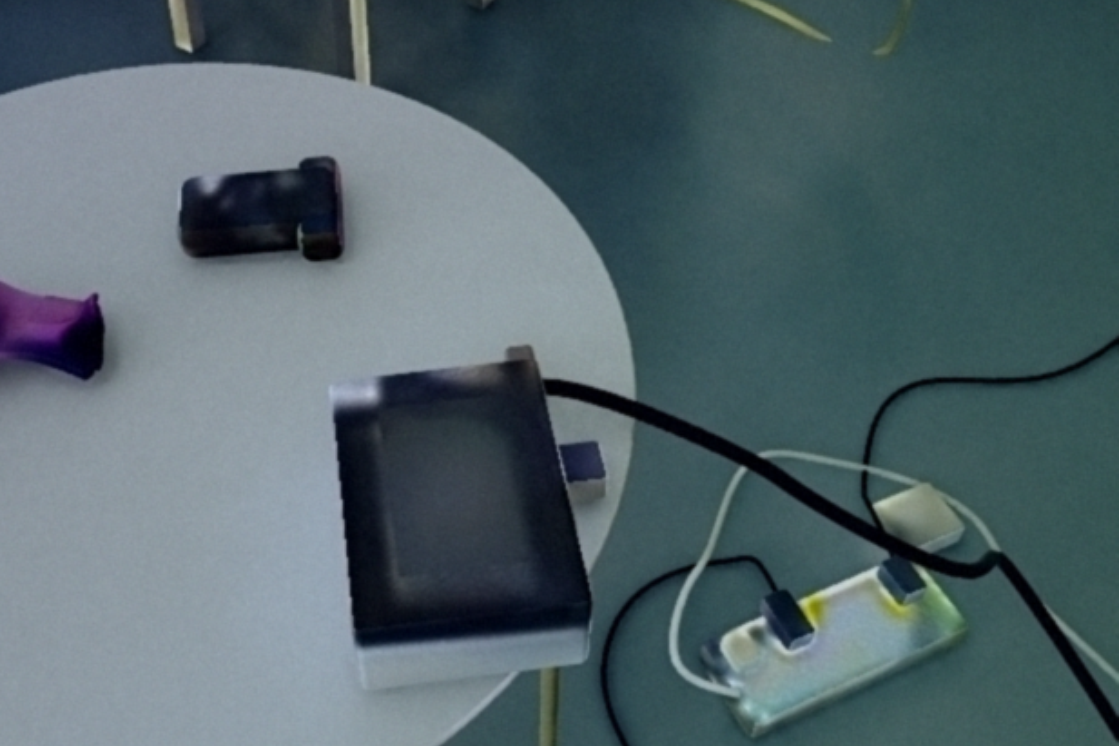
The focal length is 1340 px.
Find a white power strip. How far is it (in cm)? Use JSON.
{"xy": [827, 657], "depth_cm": 125.5}
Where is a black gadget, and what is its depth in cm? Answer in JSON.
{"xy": [309, 216], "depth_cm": 70.7}
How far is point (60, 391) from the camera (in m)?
0.67
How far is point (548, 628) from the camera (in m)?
0.53
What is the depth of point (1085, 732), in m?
1.24
